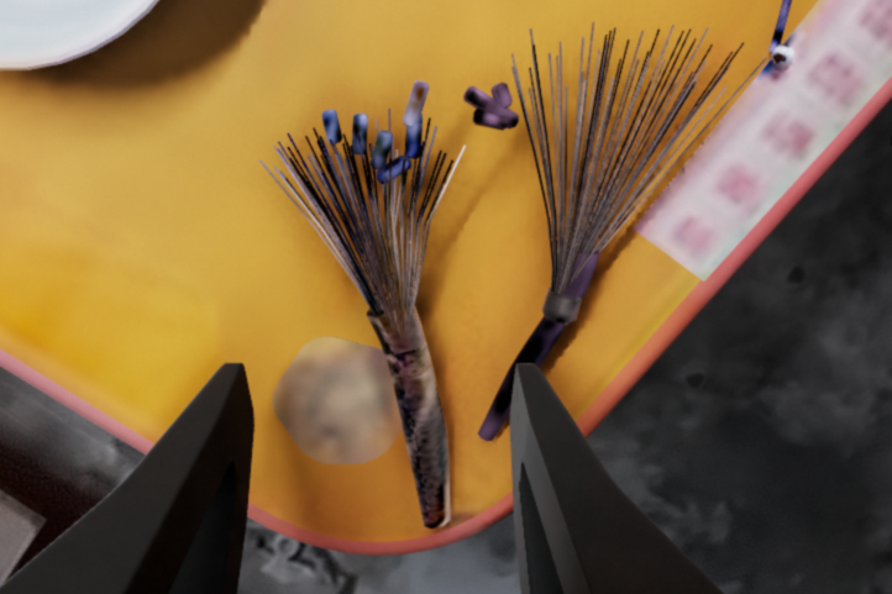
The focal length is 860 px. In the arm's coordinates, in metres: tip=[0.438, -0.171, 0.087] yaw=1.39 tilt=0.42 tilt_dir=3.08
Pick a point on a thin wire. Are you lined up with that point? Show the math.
Thin wire: pixel (777, 48)
Going straight down, the gripper lands at: (387, 357)
Error right in the image ~ 0.058 m
Error up in the image ~ 0.051 m
Image right, in the arm's axes = (cos(yaw), sin(yaw)) = (cos(1.39), sin(1.39)) = (0.180, 0.984)
Image up, in the arm's axes = (-sin(yaw), cos(yaw)) = (-0.984, 0.180)
Move = error right * image right + error up * image up = 0.058 * (0.180, 0.984) + 0.051 * (-0.984, 0.180) = (-0.040, 0.066) m
Goal = tip + move = (0.438, -0.171) + (-0.040, 0.066) = (0.398, -0.105) m
Length of the move = sqrt((-0.040)**2 + 0.066**2) = 0.077 m
Lined up (within 0.02 m)? 0.077 >= 0.02, so no
